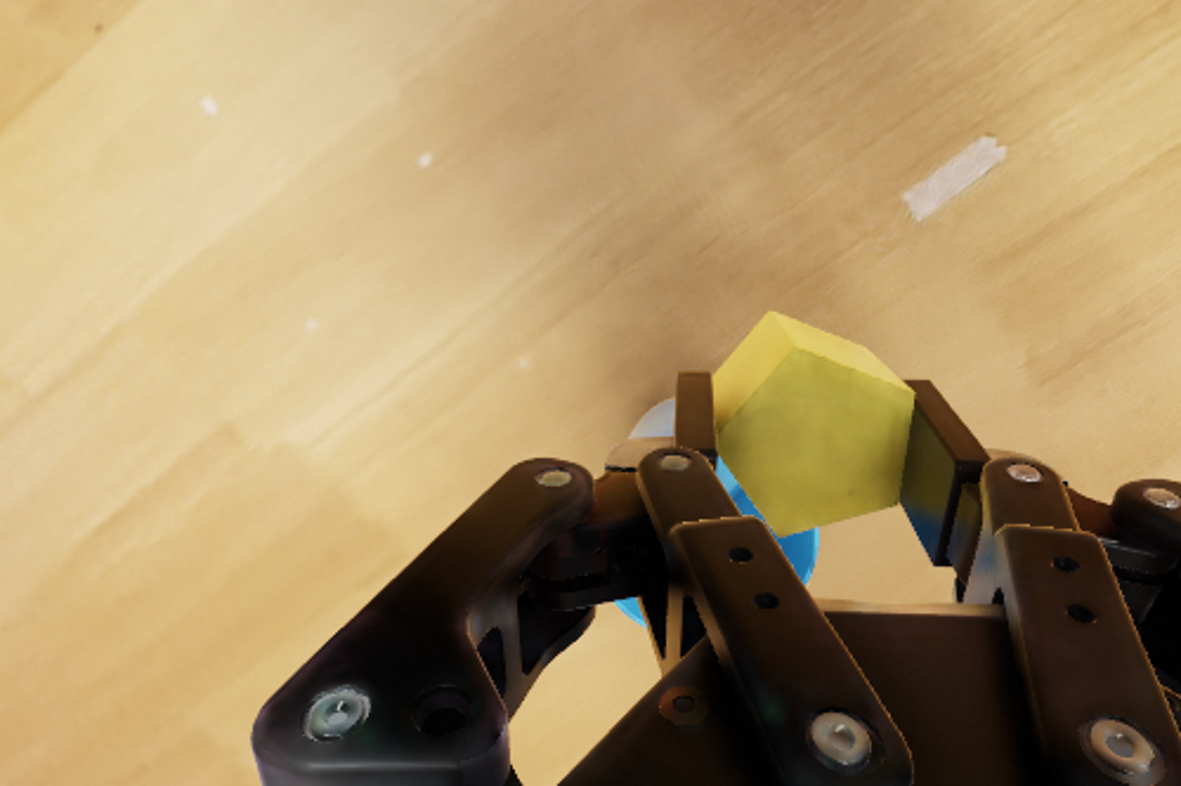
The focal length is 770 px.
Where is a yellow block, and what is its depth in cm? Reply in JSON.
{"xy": [823, 447], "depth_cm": 15.0}
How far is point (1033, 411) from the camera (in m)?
0.335
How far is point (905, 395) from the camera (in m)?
0.147
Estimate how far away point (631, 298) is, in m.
0.318
